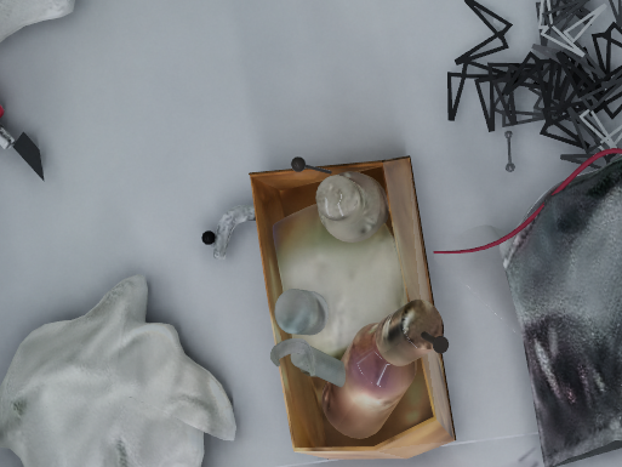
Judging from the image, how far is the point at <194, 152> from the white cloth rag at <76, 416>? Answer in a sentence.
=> The white cloth rag at <76, 416> lies at a distance from the point at <194, 152> of about 127mm.
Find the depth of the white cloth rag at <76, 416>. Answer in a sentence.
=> The range from the camera to the white cloth rag at <76, 416> is 958mm.
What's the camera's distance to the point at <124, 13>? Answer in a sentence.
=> From the viewpoint of this photo, the point at <124, 13> is 1009mm away.
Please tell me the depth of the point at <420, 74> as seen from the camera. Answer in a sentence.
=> In camera coordinates, the point at <420, 74> has a depth of 971mm.
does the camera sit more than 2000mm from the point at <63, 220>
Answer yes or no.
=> No.
